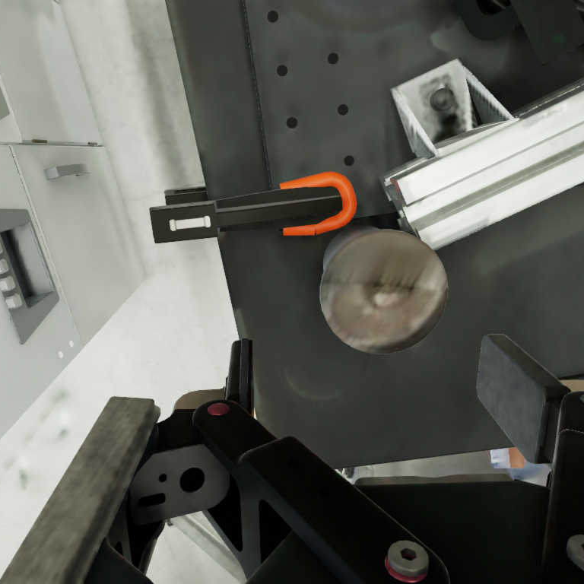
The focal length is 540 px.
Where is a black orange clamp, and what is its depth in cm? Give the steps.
Position in the image: (326, 191)
Edges: (151, 222), (356, 199)
Apparent size = √((356 - 151)² + (222 - 199)²) = 206 px
Real size ≈ 10.6 cm
Depth = focal length · real size / apparent size = 540 · 10.6 / 206 = 27.8 cm
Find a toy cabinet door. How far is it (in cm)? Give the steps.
Position in the image: (61, 201)
Edges: (56, 146), (116, 312)
Apparent size = √((116 - 56)² + (312 - 146)²) = 177 px
Real size ≈ 25.0 cm
Depth = focal length · real size / apparent size = 540 · 25.0 / 177 = 76.3 cm
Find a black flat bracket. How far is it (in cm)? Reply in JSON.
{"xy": [545, 25], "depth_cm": 22.8}
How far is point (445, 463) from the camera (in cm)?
114.9
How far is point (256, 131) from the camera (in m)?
0.295
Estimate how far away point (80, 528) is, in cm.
8.3
